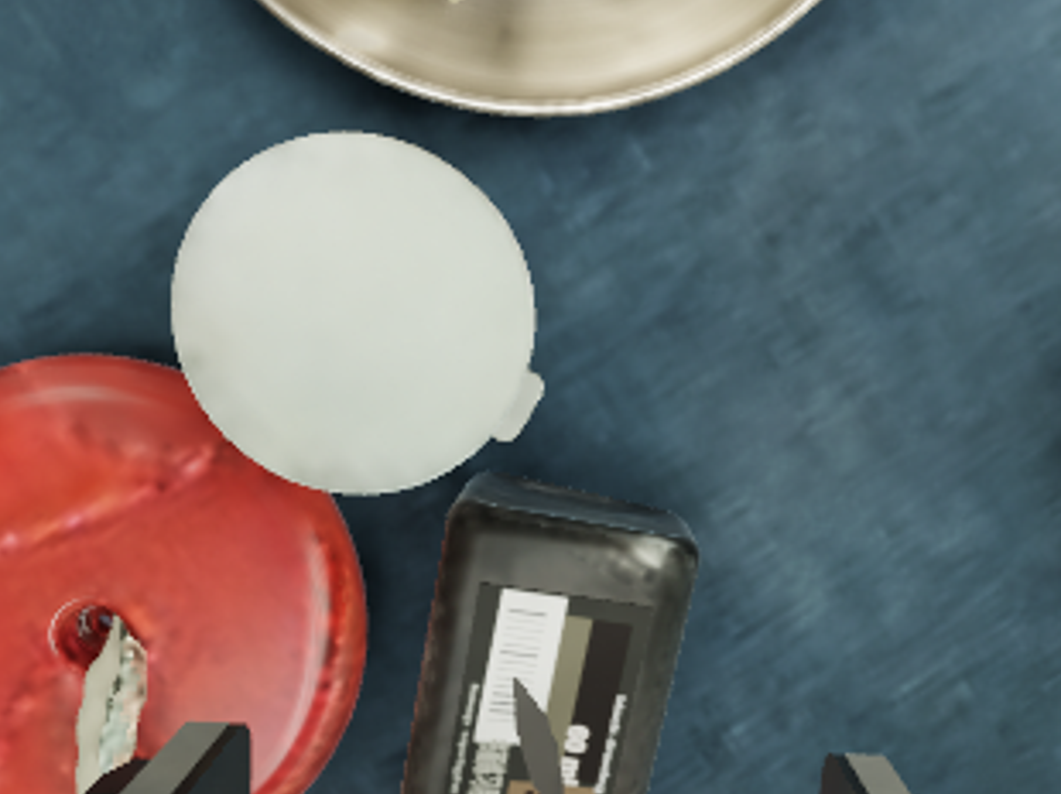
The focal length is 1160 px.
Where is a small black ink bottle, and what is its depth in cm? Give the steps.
Position in the image: (576, 658)
Edges: (417, 683), (660, 731)
Apparent size = √((660 - 417)² + (731 - 683)²) = 248 px
Real size ≈ 4.4 cm
Depth = focal length × real size / apparent size = 1160 × 4.4 / 248 = 20.6 cm
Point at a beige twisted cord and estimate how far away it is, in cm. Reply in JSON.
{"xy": [94, 716], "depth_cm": 20.1}
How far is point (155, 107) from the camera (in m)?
0.207
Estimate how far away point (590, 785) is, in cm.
20.6
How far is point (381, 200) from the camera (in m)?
0.166
